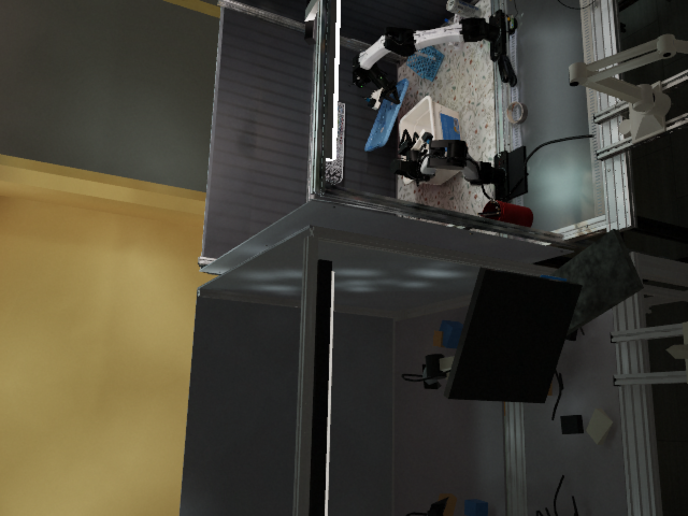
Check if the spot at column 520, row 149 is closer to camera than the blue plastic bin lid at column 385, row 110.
yes
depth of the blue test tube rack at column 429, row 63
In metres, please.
The depth is 2.98 metres.
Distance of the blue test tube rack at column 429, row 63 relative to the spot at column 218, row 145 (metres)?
About 1.02 metres.
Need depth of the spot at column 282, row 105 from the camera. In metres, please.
3.02 metres from the camera.
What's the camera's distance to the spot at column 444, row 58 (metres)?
2.98 metres from the camera.
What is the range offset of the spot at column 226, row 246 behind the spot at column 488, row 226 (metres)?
The spot at column 226, row 246 is 0.71 metres farther back.
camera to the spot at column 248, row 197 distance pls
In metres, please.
Roughly 2.85 metres from the viewpoint.
